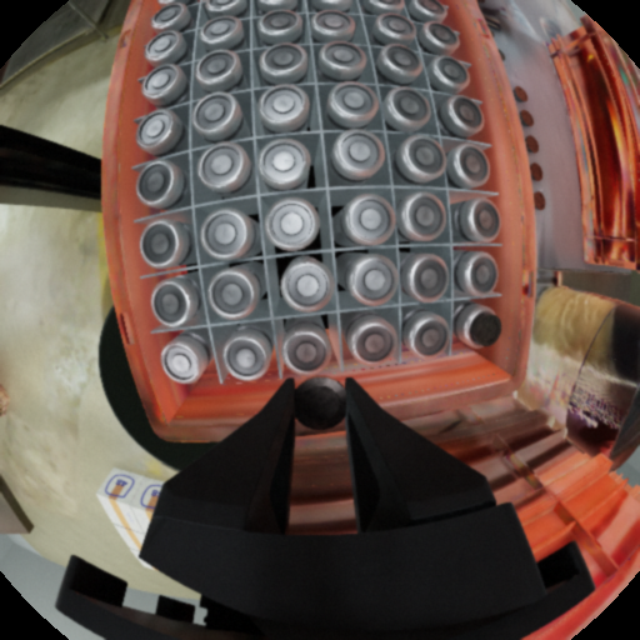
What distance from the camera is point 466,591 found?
24mm

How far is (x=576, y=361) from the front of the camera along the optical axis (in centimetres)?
19.6

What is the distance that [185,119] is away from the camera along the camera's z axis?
159 millimetres

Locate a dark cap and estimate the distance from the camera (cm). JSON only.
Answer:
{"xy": [328, 396], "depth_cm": 11.2}

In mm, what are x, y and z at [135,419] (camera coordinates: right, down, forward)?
(-749, 404, 917)

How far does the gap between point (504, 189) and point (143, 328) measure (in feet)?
0.958

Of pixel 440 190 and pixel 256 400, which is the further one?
pixel 256 400

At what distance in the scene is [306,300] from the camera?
171 mm

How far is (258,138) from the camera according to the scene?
15.1 cm

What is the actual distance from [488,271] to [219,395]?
0.776 ft

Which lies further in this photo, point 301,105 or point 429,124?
point 429,124

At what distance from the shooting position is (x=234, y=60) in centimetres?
12.4

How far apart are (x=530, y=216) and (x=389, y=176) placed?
0.375ft

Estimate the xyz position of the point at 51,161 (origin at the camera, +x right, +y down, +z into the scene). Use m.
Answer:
(-0.474, -0.279, 0.272)

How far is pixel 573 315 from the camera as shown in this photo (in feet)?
0.724

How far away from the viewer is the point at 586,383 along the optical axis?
0.179 metres

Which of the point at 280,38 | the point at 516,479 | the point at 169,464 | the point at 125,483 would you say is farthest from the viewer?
the point at 125,483

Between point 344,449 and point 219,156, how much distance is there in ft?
0.761
